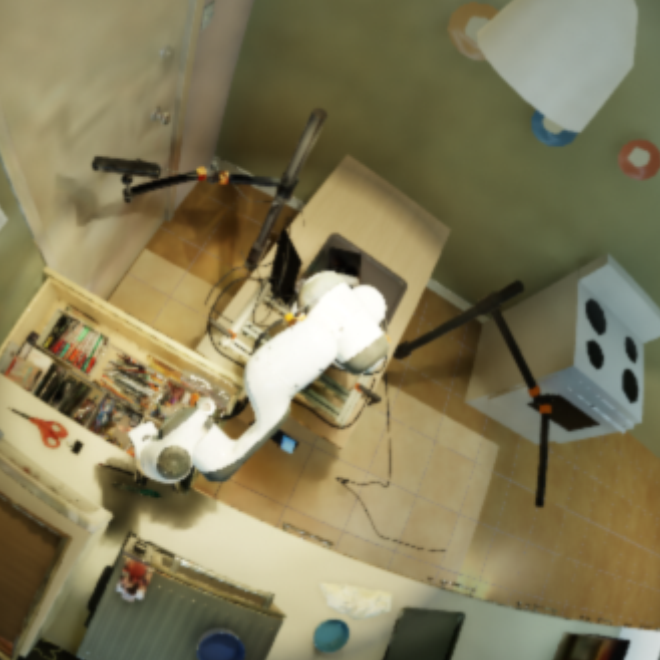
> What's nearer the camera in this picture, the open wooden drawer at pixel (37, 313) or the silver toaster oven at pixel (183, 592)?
the silver toaster oven
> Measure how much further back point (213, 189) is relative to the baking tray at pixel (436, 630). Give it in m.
1.32 m
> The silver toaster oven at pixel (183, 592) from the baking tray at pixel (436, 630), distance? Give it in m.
0.95 m
